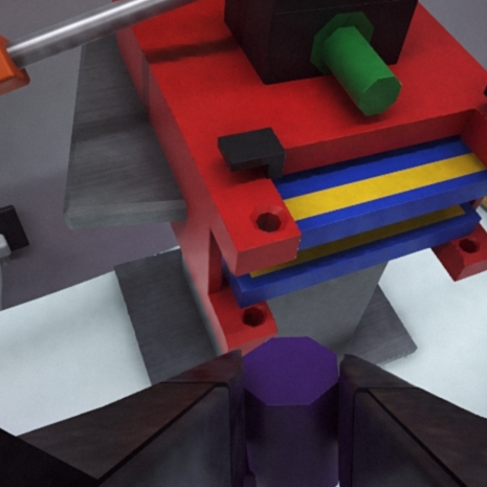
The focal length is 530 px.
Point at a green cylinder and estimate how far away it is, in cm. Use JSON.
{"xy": [347, 67], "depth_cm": 18.5}
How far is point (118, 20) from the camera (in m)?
0.175
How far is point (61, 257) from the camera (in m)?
0.878
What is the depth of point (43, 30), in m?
0.172
